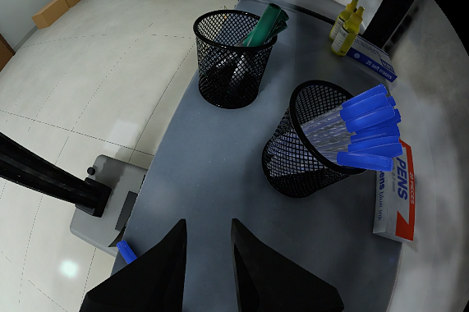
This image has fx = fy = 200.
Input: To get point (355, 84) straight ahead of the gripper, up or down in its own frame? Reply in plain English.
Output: In the tool frame, pointing straight at point (355, 84) requires the gripper to move up.
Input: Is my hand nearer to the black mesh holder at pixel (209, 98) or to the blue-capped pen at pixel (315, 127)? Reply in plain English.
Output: The nearer one: the blue-capped pen.
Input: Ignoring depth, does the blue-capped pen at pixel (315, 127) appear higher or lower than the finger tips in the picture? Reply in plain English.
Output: In the picture, the blue-capped pen at pixel (315, 127) appears higher than the finger tips.
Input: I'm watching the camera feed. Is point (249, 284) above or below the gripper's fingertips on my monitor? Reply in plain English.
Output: Point (249, 284) appears below the gripper's fingertips in the image.
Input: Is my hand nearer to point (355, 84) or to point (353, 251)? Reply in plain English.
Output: The nearer one: point (353, 251).
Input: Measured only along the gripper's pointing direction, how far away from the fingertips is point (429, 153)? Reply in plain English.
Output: That'd be 10.9 centimetres.
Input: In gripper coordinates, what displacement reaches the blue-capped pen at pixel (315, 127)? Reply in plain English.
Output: Shift 10.1 centimetres to the right, 4.5 centimetres up and 7.6 centimetres forward.
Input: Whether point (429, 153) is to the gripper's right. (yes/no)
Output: yes
